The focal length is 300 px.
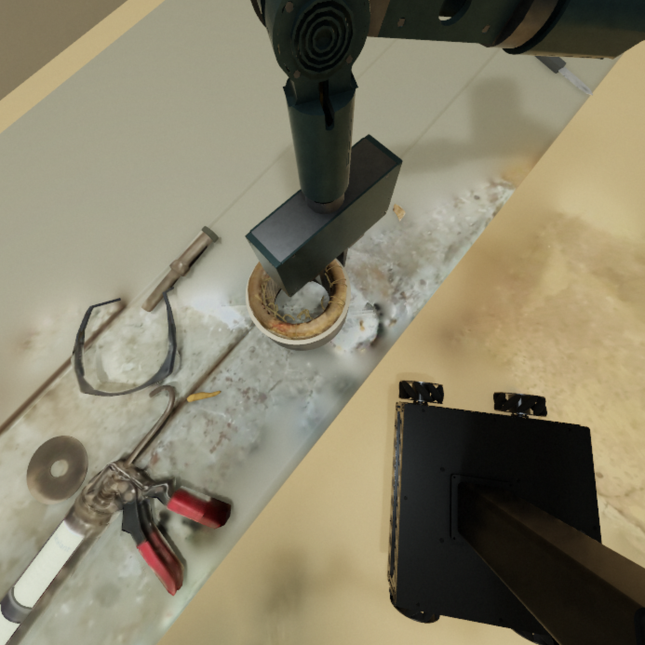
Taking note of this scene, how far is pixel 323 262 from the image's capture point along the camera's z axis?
31.4 centimetres

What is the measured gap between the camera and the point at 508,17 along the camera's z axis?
0.587 feet

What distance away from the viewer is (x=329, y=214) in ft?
0.83

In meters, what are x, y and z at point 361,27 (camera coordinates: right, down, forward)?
(0.017, -0.136, 0.132)

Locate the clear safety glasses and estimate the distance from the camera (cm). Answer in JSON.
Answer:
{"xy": [95, 383], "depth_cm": 43.9}

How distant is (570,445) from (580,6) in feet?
3.68

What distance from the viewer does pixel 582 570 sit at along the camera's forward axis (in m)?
0.49

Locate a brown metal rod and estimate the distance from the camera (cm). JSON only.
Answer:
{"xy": [151, 302], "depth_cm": 46.2}

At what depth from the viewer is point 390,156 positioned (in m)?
0.27

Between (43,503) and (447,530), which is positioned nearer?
(43,503)

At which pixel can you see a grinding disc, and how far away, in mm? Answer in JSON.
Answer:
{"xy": [60, 449], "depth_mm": 432}

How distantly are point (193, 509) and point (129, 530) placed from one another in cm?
8.4

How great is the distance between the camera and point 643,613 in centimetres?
40.6

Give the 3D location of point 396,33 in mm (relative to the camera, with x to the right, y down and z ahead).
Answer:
(42, -169, 168)

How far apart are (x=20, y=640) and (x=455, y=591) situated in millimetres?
965

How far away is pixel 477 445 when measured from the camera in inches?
37.59

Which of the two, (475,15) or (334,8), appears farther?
(475,15)

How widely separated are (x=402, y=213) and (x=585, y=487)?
3.305ft

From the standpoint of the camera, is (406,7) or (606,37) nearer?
(406,7)

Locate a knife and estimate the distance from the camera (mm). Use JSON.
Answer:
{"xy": [560, 63], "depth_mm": 558}

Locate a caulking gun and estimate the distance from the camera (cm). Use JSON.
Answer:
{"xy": [115, 489], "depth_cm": 39.0}

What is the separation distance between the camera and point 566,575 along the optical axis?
1.674 feet
